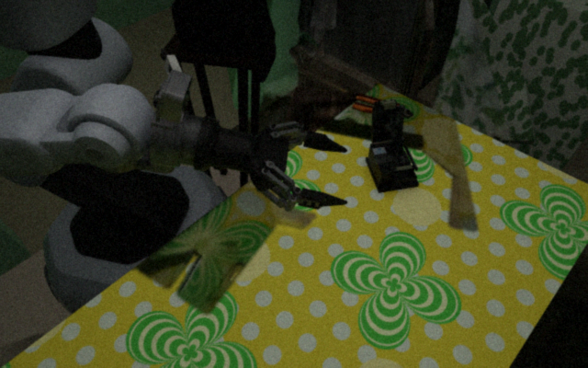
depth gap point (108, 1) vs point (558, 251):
163.6 centimetres
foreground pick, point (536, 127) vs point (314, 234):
point (314, 234)
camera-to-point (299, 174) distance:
75.4 centimetres
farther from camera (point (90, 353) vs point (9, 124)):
point (90, 353)
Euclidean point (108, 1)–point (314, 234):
224.7 centimetres
